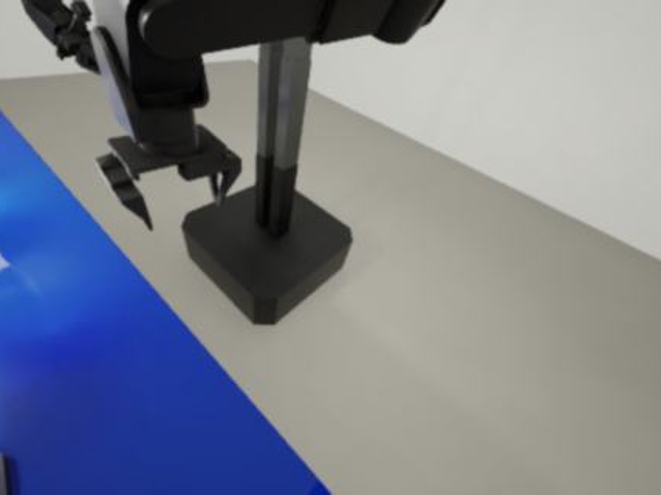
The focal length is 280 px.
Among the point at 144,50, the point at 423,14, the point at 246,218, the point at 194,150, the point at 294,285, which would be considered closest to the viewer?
the point at 144,50

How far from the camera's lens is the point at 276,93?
871mm

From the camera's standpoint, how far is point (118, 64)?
204mm

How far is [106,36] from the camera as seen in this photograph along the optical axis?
196 mm

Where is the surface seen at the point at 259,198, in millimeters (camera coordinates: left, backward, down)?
(310, -1146, -200)

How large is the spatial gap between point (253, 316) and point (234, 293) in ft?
0.403

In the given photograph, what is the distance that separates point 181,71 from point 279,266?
920 millimetres

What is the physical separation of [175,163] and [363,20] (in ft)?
0.767

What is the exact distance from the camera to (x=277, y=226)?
1162mm

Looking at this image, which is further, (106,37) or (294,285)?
(294,285)

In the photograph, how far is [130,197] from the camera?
0.261 metres

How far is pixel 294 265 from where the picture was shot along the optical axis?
1.137 m

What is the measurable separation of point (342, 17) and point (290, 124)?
0.652m

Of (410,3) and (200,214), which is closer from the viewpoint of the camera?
(410,3)

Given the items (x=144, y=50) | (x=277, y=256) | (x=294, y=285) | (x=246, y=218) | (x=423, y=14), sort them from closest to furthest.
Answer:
(x=144, y=50) < (x=423, y=14) < (x=294, y=285) < (x=277, y=256) < (x=246, y=218)

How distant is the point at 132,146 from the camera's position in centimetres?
27.0

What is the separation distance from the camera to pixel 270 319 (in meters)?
1.119

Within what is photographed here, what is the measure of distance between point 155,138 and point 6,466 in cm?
34.9

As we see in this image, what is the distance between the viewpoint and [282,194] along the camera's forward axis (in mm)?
1050

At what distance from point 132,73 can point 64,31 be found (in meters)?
0.727

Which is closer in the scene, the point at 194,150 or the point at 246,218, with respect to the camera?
the point at 194,150

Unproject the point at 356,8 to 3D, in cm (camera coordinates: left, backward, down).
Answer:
(-2.2, -25.5, -21.7)

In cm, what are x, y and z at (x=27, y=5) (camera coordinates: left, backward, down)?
(68.8, -58.2, -54.3)
